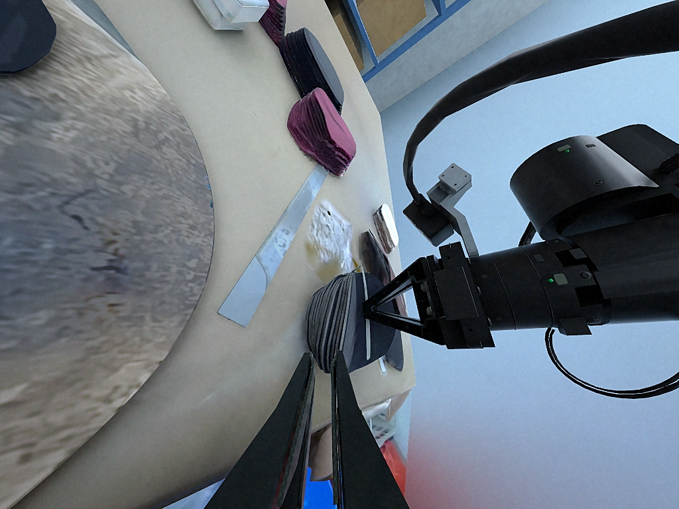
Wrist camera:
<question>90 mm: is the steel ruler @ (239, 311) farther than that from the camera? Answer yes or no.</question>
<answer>yes</answer>
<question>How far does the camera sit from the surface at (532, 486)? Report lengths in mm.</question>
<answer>around 858 mm</answer>
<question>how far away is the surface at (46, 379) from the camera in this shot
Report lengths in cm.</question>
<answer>around 7.2 cm</answer>
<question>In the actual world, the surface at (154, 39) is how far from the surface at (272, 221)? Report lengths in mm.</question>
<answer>around 157 mm</answer>
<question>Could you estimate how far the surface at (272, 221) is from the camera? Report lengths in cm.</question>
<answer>around 20.2 cm</answer>
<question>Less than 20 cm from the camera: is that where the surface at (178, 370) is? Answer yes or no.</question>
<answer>yes</answer>
